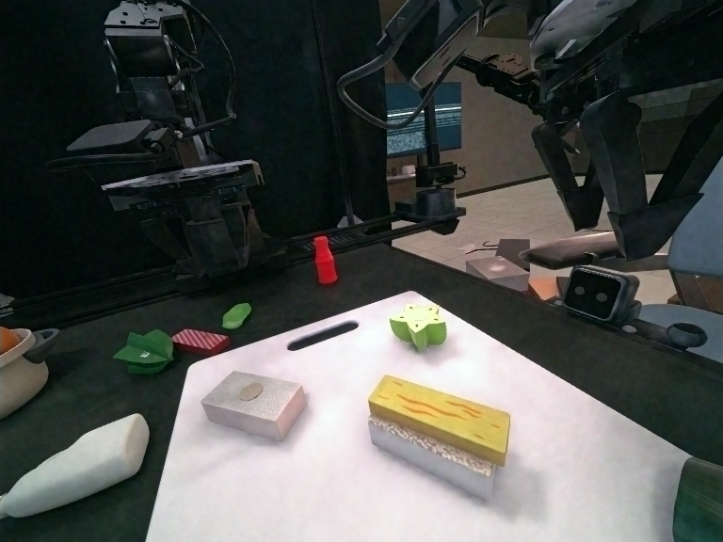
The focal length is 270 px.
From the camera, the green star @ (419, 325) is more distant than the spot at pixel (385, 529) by 10.4 centimeters.
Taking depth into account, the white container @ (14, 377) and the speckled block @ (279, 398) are 27.1 centimeters apart.
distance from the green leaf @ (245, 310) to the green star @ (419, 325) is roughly 25.9 centimeters
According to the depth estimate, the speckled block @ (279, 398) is 19.3 centimeters from the camera.
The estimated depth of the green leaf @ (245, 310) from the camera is 38.4 centimeters.
